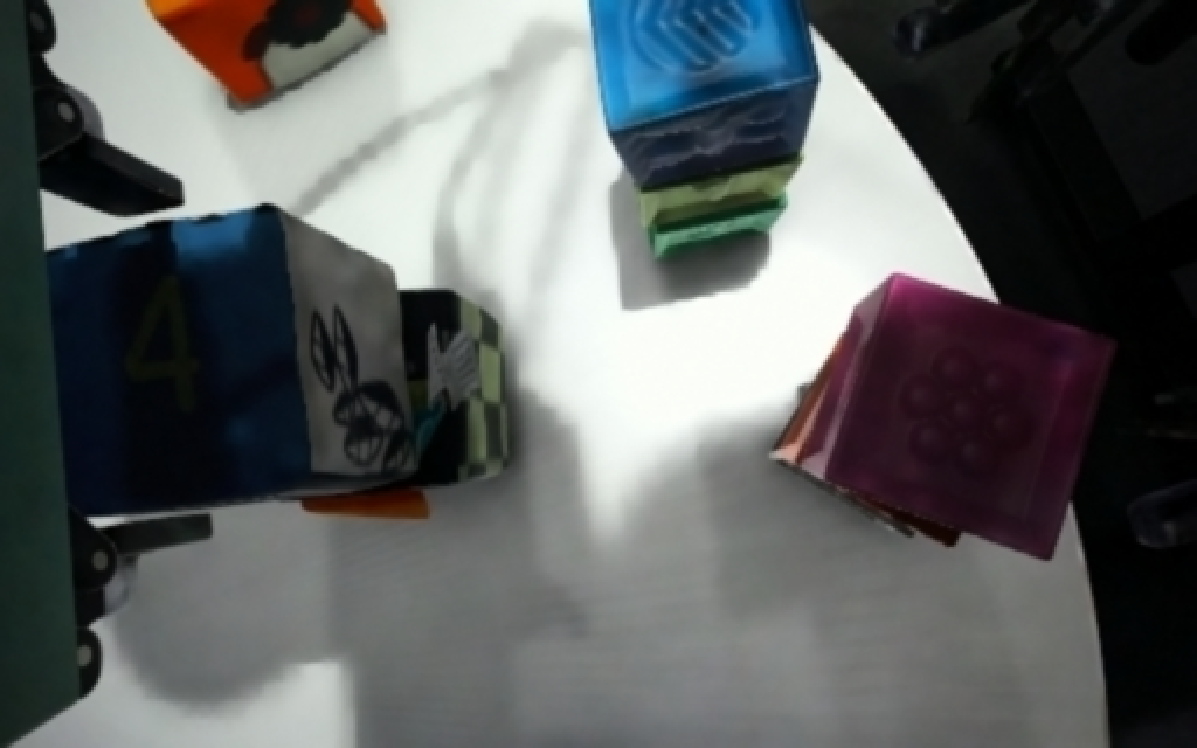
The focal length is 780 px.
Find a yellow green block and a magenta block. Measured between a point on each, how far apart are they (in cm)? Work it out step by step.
Yellow green block: at (782, 169), depth ~ 26.7 cm
Magenta block: at (941, 363), depth ~ 18.8 cm
Difference in the image plane ~ 7.0 cm
Depth difference = 26.7 - 18.8 = 7.9 cm
Total distance = sqrt(difference in the image plane**2 + depth difference**2) = sqrt(7.0**2 + 7.9**2) = 10.6 cm
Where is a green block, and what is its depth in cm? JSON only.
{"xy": [693, 232], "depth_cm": 33.6}
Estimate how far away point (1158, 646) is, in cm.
96.2
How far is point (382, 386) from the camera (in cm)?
25.7
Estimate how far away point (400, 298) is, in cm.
29.4
